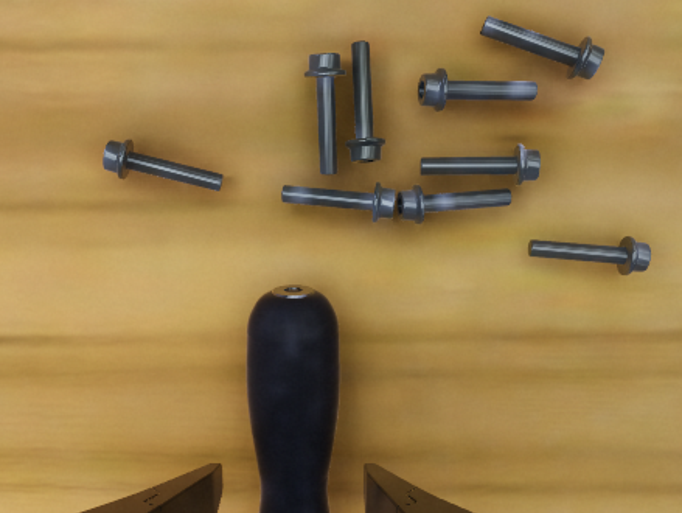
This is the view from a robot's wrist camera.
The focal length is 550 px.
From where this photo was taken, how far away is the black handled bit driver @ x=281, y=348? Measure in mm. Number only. 163
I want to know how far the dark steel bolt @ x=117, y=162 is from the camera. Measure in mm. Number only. 169
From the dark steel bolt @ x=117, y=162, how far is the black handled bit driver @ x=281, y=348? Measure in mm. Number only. 77
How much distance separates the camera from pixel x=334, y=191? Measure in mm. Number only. 177
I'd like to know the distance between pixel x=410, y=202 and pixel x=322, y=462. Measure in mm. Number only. 88
